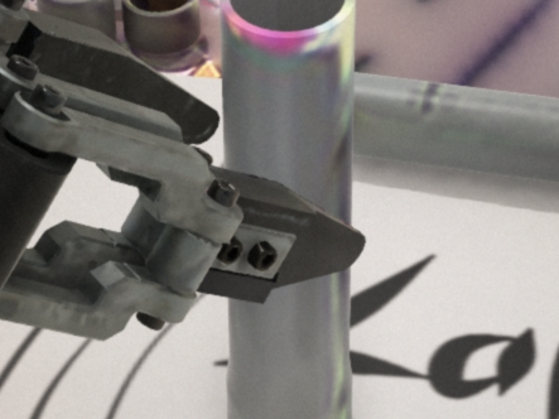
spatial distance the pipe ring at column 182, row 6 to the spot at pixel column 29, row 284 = 10 inches.
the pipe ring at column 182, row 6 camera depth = 25 inches.
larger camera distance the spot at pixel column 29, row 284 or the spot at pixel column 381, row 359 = The spot at pixel column 381, row 359.
